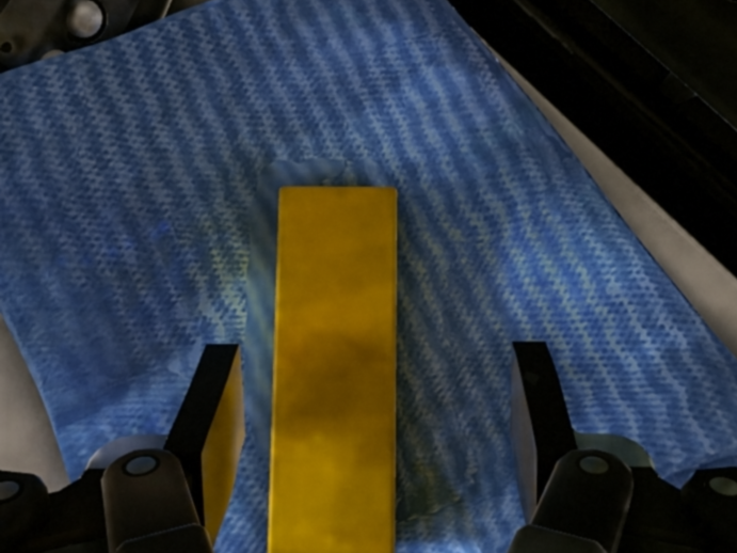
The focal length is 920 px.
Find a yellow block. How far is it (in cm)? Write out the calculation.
Location: (319, 453)
Opposite edges: (273, 369), (395, 371)
Size in the image = sqrt((395 - 273)**2 + (371 - 369)**2) = 122 px
True size ~ 2.7 cm
Distance from the camera = focal length * true size / size in the image = 920 * 2.7 / 122 = 20.4 cm
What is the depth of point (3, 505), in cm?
13.1
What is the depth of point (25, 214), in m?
0.203
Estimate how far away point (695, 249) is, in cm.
23.9
